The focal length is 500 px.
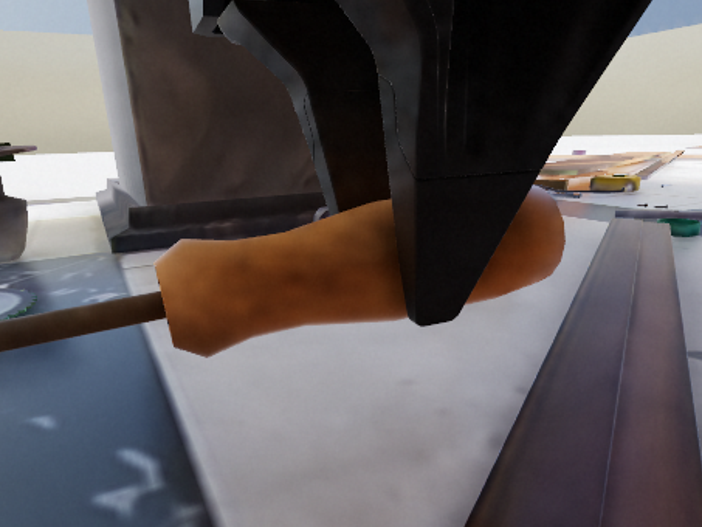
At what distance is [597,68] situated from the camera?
0.298 ft

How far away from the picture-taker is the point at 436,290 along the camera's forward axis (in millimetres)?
104

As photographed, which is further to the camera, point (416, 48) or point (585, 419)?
point (585, 419)

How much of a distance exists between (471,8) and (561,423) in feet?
0.405

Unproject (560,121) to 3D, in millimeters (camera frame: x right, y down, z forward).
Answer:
(39, -25, 95)

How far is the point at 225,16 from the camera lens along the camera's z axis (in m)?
0.128

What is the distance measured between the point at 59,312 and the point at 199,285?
0.027 m

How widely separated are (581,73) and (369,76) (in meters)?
0.055

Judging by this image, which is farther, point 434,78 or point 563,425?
point 563,425

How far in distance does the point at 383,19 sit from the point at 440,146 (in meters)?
0.022

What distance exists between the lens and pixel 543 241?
0.121 meters

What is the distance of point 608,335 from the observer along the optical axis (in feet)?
0.726

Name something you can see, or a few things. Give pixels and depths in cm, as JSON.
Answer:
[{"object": "reddish brown wooden plank", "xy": [602, 447], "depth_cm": 14.1}, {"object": "orange handled screwdriver", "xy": [346, 270], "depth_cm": 10.4}]

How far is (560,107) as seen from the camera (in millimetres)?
94

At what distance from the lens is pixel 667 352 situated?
207 millimetres

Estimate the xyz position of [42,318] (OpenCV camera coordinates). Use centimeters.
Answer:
(-5.7, 1.1, 9.2)

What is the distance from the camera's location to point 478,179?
9.4 centimetres
